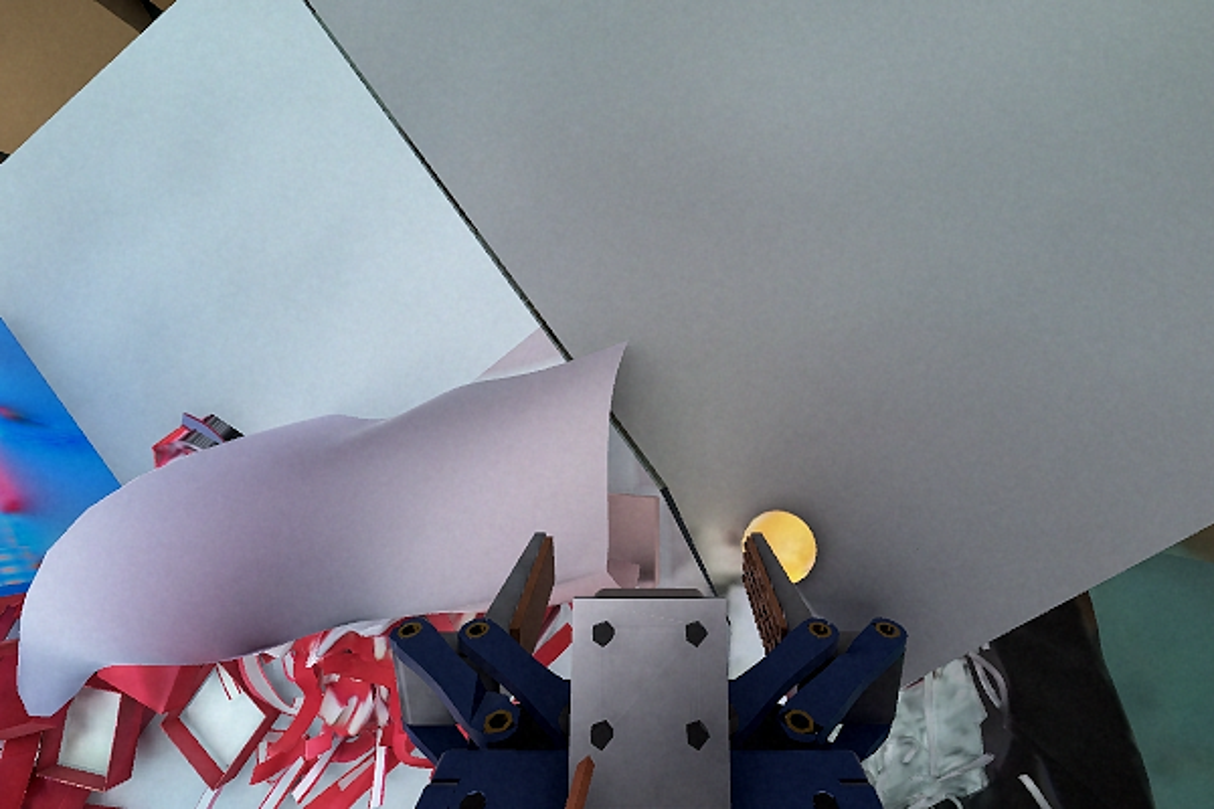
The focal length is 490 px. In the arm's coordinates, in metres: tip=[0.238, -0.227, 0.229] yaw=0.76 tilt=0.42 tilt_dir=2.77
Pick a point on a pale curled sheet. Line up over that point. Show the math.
Pale curled sheet: at (340, 547)
Spot straight below the gripper: (696, 502)
Error right in the picture ~ -0.253 m
Error up in the picture ~ -0.028 m
Picture right, in the arm's axes = (cos(yaw), sin(yaw)) = (cos(0.76), sin(0.76)) = (0.725, 0.689)
Picture up, in the arm's axes = (-sin(yaw), cos(yaw)) = (-0.689, 0.725)
Move = error right * picture right + error up * picture up = -0.253 * (0.725, 0.689) + (-0.028) * (-0.689, 0.725) = (-0.164, -0.195) m
New position = tip + move = (0.238, -0.227) + (-0.164, -0.195) = (0.074, -0.422) m
Length of the move = sqrt((-0.164)**2 + (-0.195)**2) = 0.255 m
Already lined up (within 0.02 m)? 0.255 >= 0.02, so no
